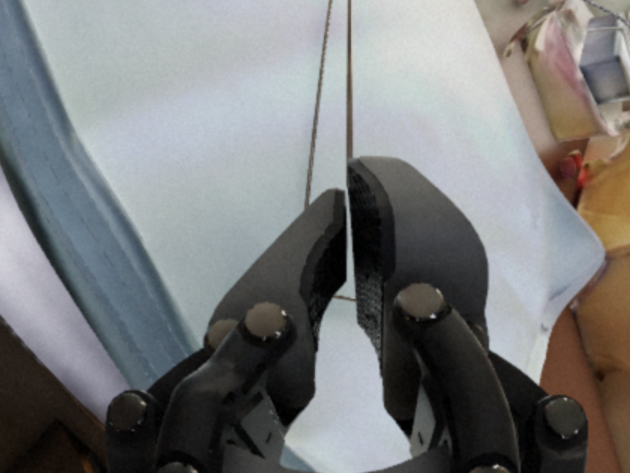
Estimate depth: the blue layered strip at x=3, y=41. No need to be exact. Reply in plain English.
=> Close to 12 cm.
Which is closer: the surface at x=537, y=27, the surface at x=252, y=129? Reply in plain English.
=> The surface at x=252, y=129 is nearer.
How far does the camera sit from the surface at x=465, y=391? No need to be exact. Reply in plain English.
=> Depth: 6 cm.
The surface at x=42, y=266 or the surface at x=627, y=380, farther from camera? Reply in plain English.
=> The surface at x=627, y=380 sits farther back.
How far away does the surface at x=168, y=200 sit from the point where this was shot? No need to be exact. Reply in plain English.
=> The camera is 15 cm from the surface at x=168, y=200.
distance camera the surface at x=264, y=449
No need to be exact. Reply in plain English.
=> Maybe 9 cm.
